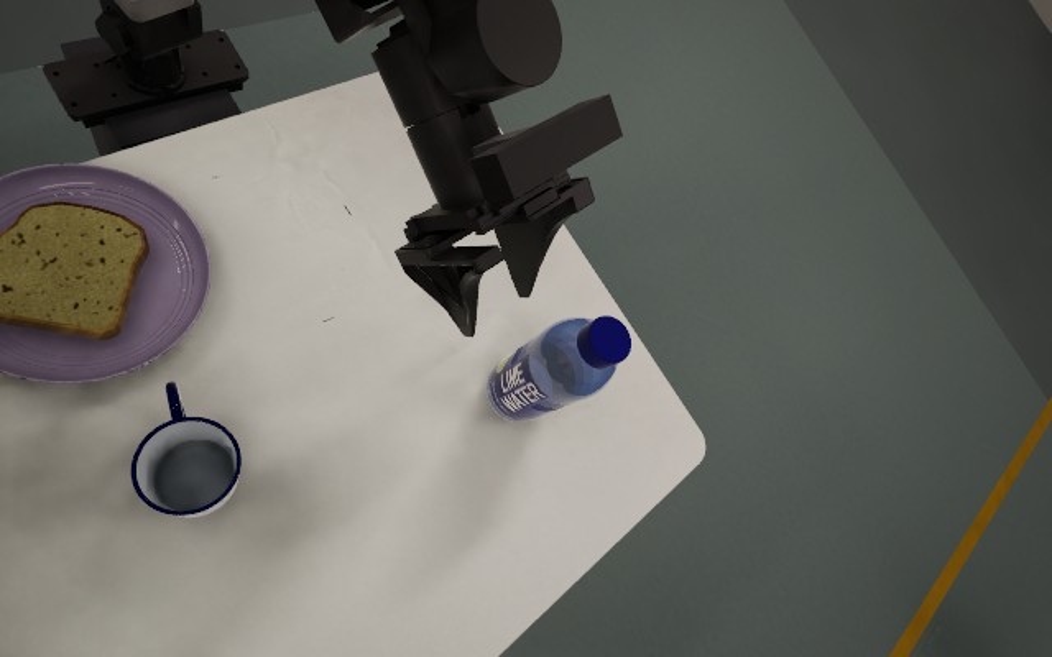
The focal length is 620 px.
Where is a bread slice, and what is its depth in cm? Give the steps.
Pixel: (84, 245)
Endpoints: (60, 333), (81, 204)
Apparent size = √((81 − 60)² + (333 − 204)²) = 131 px
Physical size ≈ 11.6 cm
Distance from the camera = focal length × physical size / apparent size = 620 × 11.6 / 131 = 54.9 cm
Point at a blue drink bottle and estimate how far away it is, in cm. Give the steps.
Pixel: (567, 353)
Endpoints: (544, 330), (573, 402)
Apparent size = √((573 − 544)² + (402 − 330)²) = 78 px
Physical size ≈ 6.9 cm
Distance from the camera = focal length × physical size / apparent size = 620 × 6.9 / 78 = 54.8 cm
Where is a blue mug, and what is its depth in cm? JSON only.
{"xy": [203, 467], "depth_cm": 53.5}
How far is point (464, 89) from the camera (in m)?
0.340
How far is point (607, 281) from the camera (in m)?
1.787
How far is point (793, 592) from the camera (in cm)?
172.3
